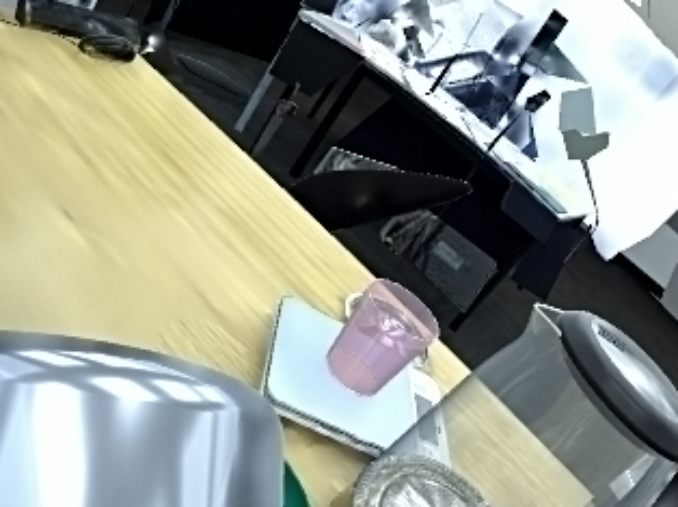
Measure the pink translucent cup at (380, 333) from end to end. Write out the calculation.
Real span: about 10.6 cm
Edge pixels: (334, 379), (416, 298)
Span in pixels = sqrt((416 - 334)^2 + (379 - 298)^2) = 115 px
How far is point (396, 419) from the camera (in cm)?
51.6
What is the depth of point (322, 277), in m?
0.69
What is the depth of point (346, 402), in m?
0.49
